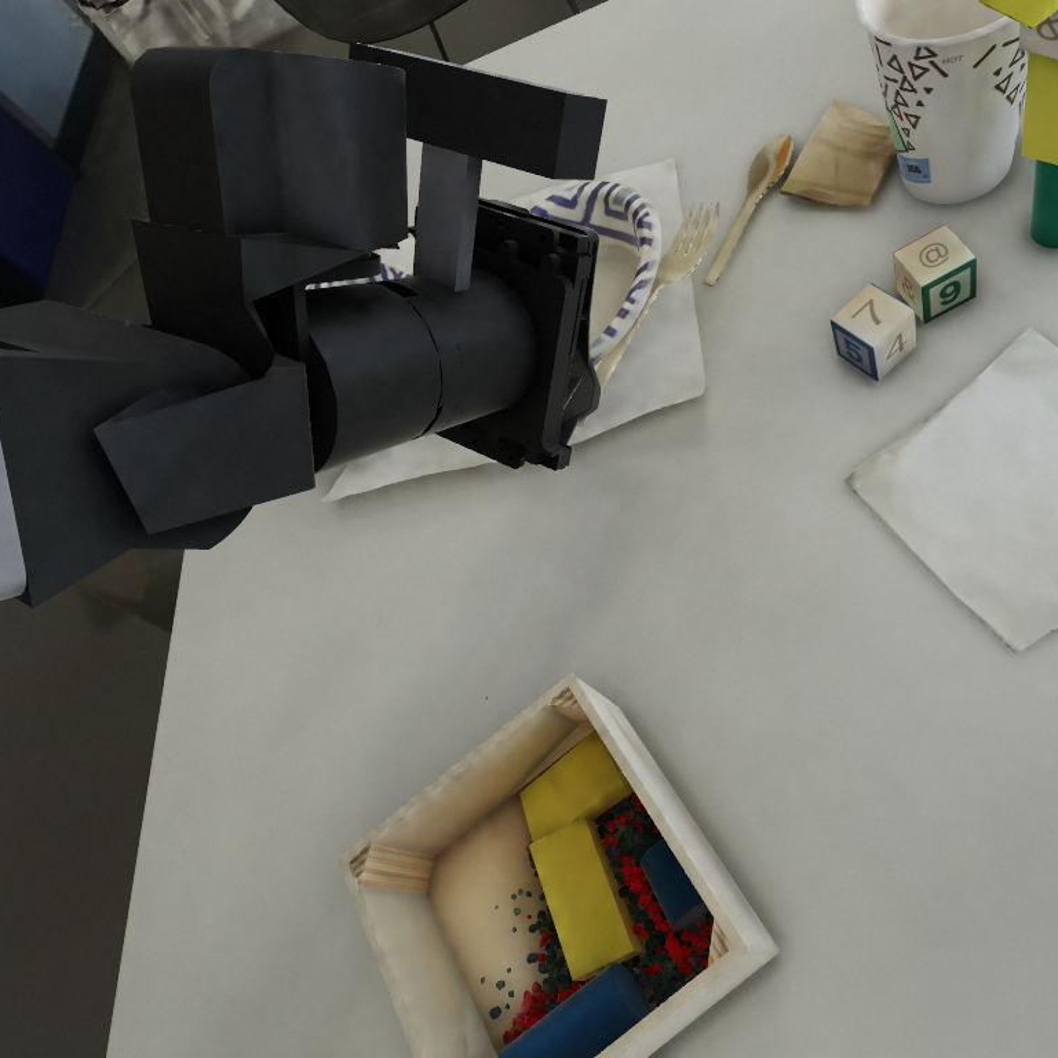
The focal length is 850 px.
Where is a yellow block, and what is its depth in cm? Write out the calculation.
Location: (591, 942)
Edges: (549, 911), (618, 886)
Apparent size = √((618 − 549)² + (911 − 886)²) = 73 px
Physical size ≈ 3.2 cm
Depth = focal length × physical size ÷ apparent size = 850 × 3.2 ÷ 73 = 37.3 cm
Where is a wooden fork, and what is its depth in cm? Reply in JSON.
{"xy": [671, 262], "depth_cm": 48.0}
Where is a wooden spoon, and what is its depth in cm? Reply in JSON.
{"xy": [774, 156], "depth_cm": 54.3}
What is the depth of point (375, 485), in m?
0.523
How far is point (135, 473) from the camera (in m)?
0.198
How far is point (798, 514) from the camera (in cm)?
43.5
